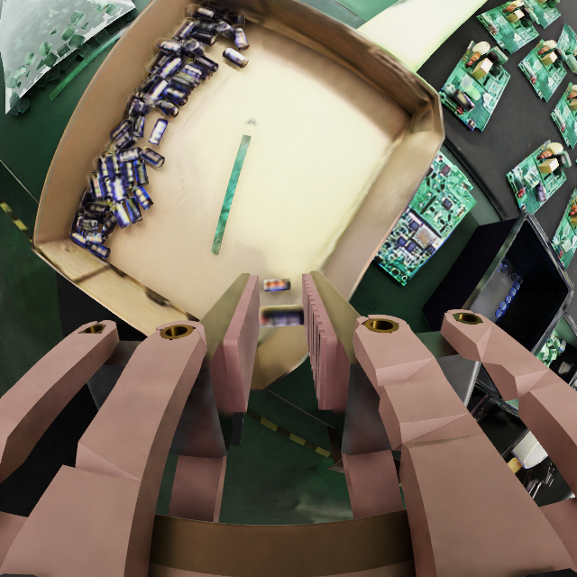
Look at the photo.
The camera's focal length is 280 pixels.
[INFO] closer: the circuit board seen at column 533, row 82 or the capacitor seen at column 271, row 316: The capacitor.
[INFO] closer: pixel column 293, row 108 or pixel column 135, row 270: Pixel column 293, row 108.
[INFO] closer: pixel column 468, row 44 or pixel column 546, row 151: Pixel column 468, row 44.
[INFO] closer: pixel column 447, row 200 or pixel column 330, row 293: Pixel column 330, row 293.
